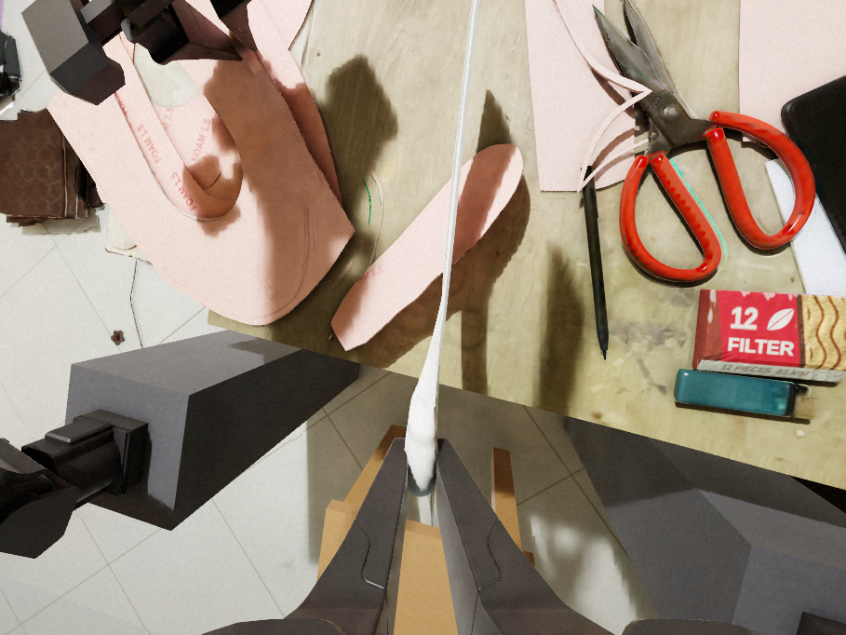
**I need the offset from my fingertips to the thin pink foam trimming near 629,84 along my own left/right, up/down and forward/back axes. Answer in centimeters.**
right 15.3, up 10.7, forward 22.1

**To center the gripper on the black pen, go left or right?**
right

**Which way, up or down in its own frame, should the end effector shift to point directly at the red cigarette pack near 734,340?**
down

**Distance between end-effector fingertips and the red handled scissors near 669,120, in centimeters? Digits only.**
29.6

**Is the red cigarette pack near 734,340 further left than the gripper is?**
nope

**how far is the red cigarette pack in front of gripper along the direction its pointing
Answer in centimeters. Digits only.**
13.9

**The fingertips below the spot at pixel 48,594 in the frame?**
nope

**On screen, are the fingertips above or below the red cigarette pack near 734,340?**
below

